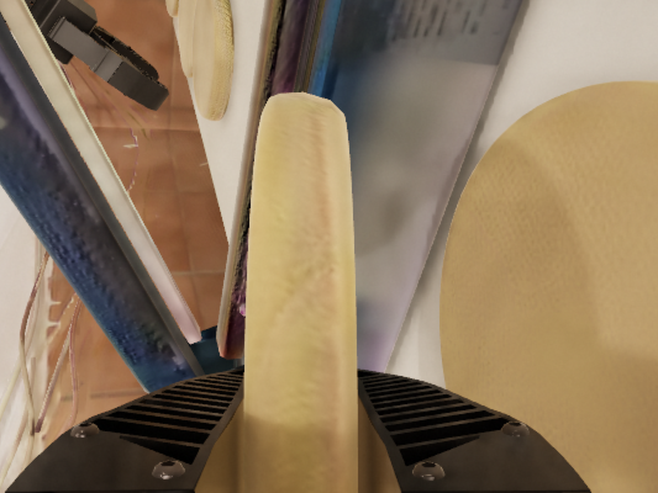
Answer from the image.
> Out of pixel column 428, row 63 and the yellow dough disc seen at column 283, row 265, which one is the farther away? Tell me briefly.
Pixel column 428, row 63.
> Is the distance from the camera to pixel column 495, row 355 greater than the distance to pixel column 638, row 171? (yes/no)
Yes.
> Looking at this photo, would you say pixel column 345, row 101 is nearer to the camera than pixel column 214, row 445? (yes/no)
No.
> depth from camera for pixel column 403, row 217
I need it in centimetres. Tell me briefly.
28.2 cm.
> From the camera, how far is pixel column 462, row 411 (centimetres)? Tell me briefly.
It's roughly 10.8 cm from the lens.
